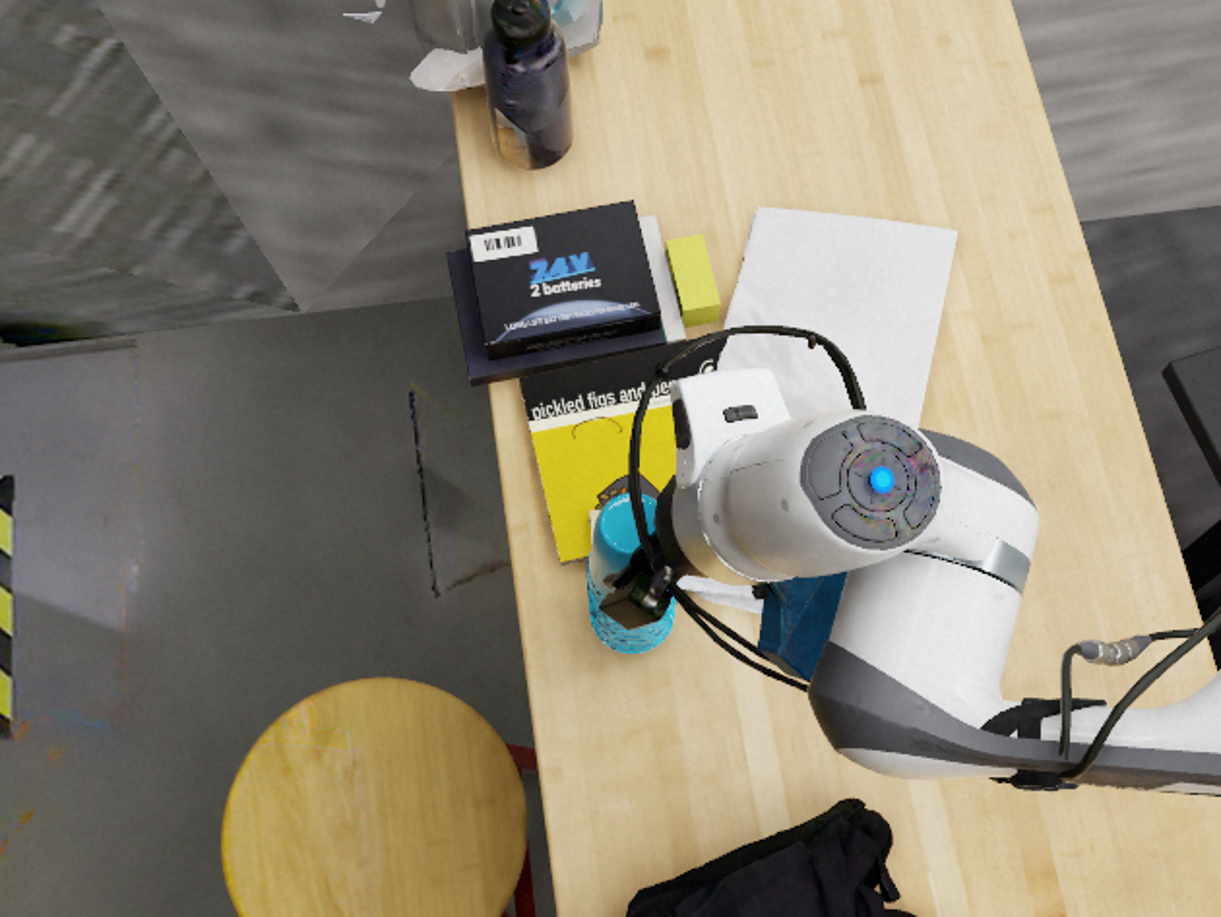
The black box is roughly 0.5 feet across.
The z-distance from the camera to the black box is 4.2 feet.
